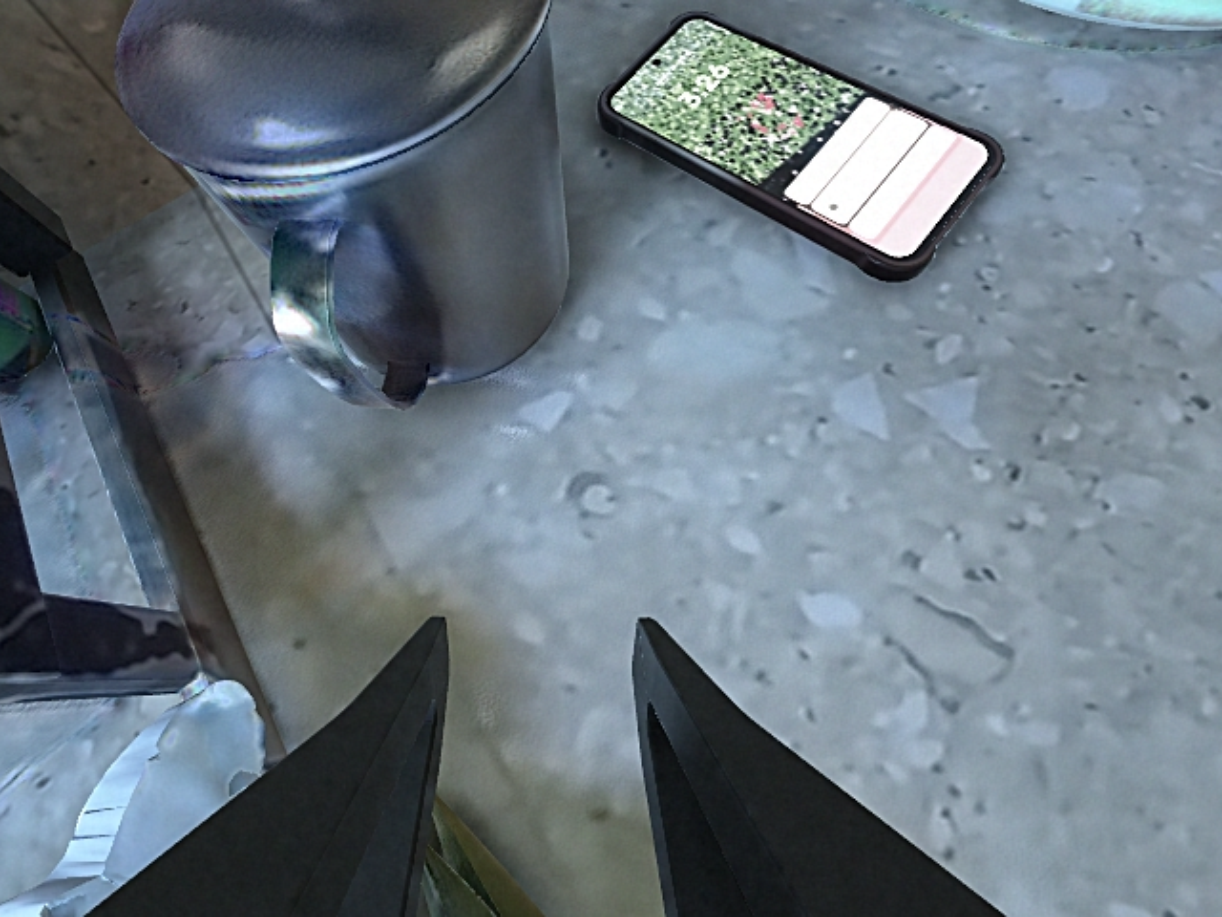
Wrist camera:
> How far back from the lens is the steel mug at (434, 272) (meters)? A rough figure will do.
Roughly 0.17 meters
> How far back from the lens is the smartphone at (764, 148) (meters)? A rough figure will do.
Roughly 0.26 meters
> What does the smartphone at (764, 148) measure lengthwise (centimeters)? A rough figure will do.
Roughly 17 centimeters
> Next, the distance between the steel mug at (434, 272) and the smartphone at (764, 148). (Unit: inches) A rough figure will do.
Roughly 7 inches
